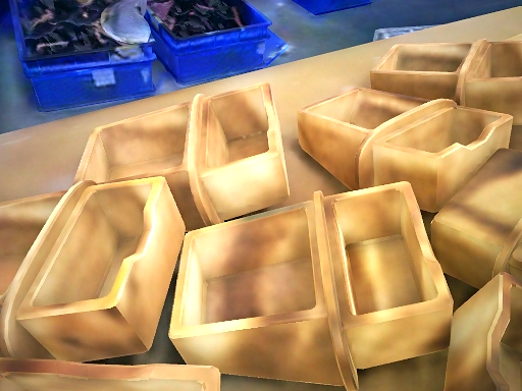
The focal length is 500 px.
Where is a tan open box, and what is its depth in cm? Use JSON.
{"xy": [238, 318], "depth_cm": 17.8}
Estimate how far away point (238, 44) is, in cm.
166.6
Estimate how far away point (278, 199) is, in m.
0.204
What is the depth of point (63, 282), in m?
0.159
